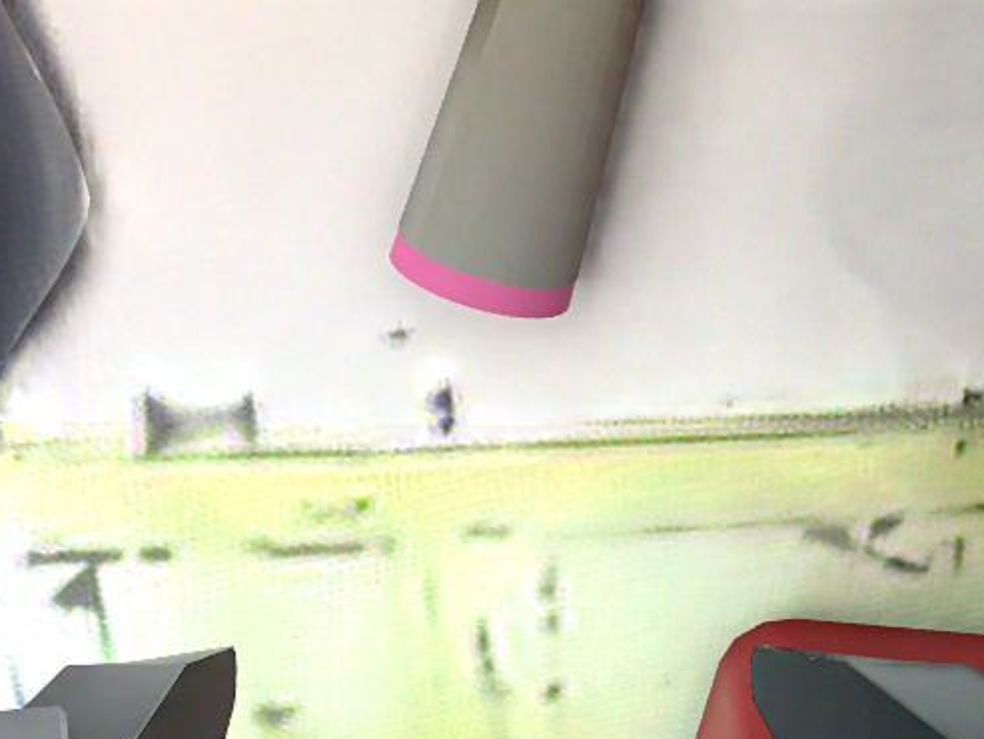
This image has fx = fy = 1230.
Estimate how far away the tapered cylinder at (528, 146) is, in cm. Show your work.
True span ≈ 4.7 cm
Opposite edges: (435, 123), (604, 166)
Span in pixels = √((604 − 435)² + (166 − 123)²) = 174 px
Depth = focal length × true span / span in pixels = 1230 × 4.7 / 174 = 33.2 cm
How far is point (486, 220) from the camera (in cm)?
32.3
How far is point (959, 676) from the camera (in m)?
0.117
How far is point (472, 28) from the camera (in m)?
0.322
